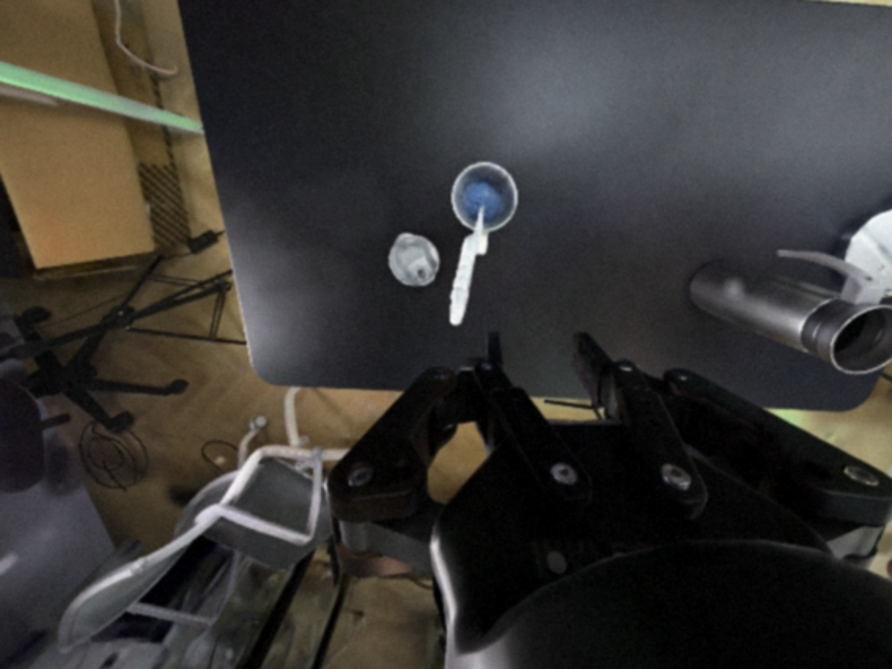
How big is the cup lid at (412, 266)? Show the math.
Actual span ≈ 8.9 cm
Endpoints: (408, 284), (419, 236)
Apparent span = √((419 − 408)² + (284 − 236)²) = 49 px
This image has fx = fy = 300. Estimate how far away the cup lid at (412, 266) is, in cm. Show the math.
Depth = focal length × actual span ÷ apparent span = 300 × 8.9 ÷ 49 = 54.5 cm
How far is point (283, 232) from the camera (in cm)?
51.7
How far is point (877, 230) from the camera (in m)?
0.500
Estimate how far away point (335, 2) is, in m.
0.420
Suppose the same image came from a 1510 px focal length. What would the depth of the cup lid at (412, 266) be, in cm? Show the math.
Depth = focal length × actual span ÷ apparent span = 1510 × 8.9 ÷ 49 = 274.3 cm
